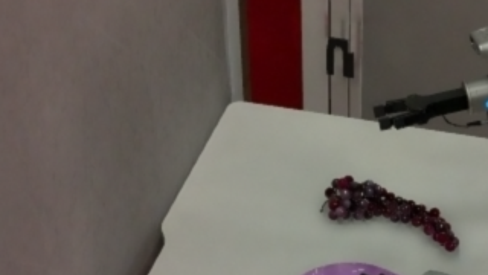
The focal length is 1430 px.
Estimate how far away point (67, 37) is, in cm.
199.1
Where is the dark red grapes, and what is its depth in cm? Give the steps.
Position in the image: (349, 200)
Opposite edges: (324, 192), (451, 227)
Size in pixels = √((451 - 324)² + (227 - 192)²) = 132 px
Actual size ≈ 23.4 cm
Depth = focal length × actual size / size in pixels = 1430 × 23.4 / 132 = 253.5 cm
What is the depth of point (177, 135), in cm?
252.3
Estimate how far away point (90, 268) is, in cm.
222.0
